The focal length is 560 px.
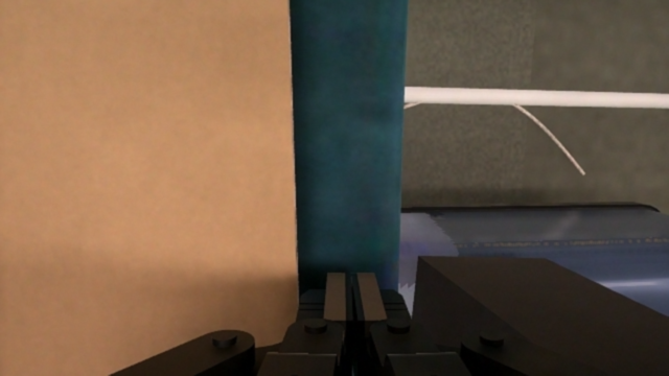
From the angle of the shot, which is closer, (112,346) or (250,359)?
(250,359)

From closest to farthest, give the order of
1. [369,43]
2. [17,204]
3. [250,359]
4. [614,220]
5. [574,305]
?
1. [250,359]
2. [17,204]
3. [369,43]
4. [574,305]
5. [614,220]

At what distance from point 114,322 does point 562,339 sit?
0.994 feet

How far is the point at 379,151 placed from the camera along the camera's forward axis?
16.4 centimetres

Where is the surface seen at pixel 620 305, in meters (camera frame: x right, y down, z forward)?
(0.225, 0.093, 0.441)

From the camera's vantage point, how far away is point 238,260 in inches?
5.89

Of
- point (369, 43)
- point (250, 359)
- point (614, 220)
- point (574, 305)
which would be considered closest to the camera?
point (250, 359)

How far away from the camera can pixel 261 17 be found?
0.141 meters

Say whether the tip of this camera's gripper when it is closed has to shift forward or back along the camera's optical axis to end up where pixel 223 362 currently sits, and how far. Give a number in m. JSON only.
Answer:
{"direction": "back", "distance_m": 0.052}

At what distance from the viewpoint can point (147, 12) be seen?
0.445ft

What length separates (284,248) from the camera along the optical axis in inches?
5.98

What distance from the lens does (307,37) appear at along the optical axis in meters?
0.154

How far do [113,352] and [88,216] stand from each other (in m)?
0.037

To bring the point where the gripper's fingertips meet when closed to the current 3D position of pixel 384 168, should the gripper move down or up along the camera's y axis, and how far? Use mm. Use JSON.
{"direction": "up", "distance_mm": 41}

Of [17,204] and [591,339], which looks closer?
[17,204]

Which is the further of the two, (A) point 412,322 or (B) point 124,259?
(B) point 124,259

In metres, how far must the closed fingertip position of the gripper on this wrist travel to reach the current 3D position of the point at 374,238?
0.024

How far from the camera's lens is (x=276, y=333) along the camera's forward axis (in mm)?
155

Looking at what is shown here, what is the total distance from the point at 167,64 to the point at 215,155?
0.025m

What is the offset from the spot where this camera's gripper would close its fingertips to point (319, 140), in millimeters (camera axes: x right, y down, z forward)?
(-9, -49, 3)

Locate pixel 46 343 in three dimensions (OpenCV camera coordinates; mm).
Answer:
(-73, 40, 143)

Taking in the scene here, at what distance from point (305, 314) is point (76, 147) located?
0.069 metres

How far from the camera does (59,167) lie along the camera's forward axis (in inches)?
5.39

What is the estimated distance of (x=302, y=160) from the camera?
15.9cm

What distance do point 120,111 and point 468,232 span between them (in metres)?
0.564

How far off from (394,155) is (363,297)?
4.7 centimetres

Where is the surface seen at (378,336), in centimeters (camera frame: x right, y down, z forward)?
(0.9, 3.0, 11.4)
